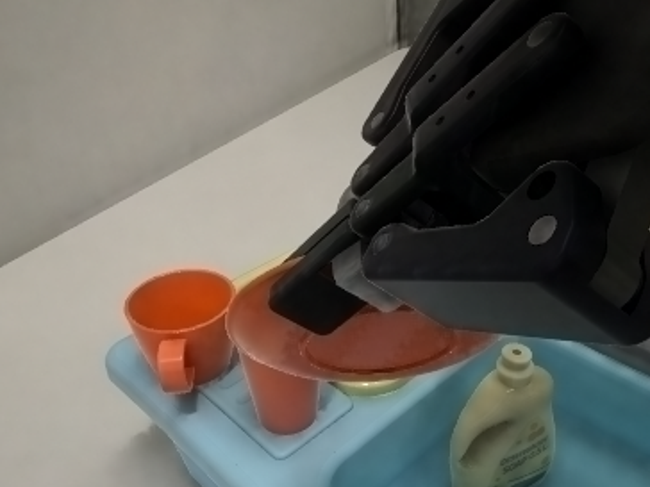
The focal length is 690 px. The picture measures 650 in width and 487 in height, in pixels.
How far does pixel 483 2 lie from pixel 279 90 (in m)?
0.854

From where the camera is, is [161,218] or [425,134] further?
[161,218]

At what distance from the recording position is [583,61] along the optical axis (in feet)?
0.423

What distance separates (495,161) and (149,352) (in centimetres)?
26.2

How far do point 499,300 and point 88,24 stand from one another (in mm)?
691

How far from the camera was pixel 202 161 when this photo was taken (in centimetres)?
89.2

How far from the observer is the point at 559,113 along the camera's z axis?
12.6 cm

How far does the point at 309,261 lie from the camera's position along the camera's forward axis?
0.603 ft

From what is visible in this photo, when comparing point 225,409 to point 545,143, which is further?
point 225,409

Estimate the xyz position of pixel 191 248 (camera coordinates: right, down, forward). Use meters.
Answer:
(-0.133, 0.006, 0.703)

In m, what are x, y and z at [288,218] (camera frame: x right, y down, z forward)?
(-0.039, -0.027, 0.746)

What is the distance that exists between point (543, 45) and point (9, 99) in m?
0.638

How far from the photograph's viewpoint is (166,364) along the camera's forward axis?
1.096 ft

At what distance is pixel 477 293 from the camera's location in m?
0.125

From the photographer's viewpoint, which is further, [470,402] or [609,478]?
[609,478]

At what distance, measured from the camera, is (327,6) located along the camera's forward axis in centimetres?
106.5

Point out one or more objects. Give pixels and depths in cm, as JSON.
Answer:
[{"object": "orange cup", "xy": [183, 321], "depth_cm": 40.2}]

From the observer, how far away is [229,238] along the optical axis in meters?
0.717
